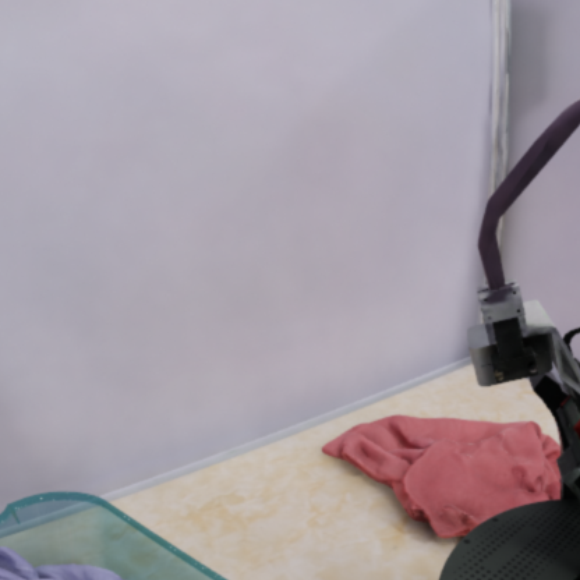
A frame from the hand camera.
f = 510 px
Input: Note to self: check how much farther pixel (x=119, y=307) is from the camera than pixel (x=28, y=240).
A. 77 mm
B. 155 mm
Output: A
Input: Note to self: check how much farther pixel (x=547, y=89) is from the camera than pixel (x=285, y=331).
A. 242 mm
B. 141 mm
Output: B
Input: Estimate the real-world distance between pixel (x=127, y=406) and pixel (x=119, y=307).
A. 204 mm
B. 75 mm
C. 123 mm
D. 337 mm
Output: C
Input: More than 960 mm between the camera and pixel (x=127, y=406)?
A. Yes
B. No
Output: B
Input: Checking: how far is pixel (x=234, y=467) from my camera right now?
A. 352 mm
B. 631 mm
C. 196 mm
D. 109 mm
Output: B
